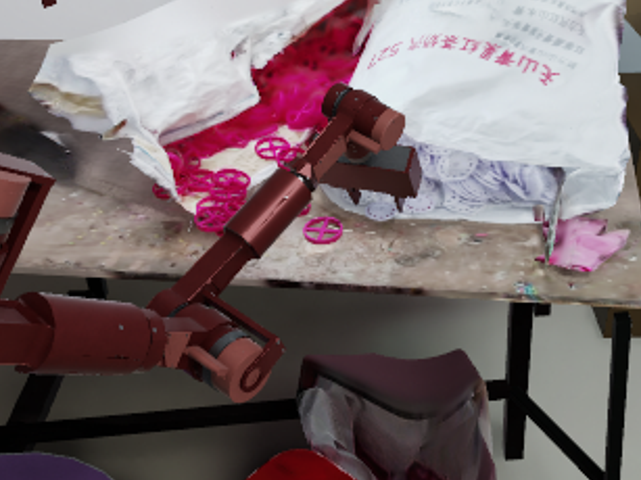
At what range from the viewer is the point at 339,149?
1.13m

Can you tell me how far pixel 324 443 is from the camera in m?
1.42

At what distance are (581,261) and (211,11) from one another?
0.86m

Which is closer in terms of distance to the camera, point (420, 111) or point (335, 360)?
point (420, 111)

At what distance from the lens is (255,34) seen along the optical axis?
69.75 inches

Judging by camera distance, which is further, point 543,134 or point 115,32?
point 115,32

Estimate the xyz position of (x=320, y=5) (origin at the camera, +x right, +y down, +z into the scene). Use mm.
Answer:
(0, -499, 1868)

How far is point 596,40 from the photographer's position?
1.63 m

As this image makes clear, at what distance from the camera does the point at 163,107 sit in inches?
60.78

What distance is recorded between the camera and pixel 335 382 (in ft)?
5.16

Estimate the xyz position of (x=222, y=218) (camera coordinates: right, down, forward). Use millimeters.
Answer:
(-160, -36, 1446)

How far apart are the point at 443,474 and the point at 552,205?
54.3cm

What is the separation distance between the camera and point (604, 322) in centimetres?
218.0

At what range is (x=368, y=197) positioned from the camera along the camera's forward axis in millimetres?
1475

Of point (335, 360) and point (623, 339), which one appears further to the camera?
point (335, 360)

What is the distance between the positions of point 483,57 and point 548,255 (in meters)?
0.45

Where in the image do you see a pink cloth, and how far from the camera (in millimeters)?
(577, 243), 1324 millimeters

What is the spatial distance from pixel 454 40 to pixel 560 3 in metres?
0.27
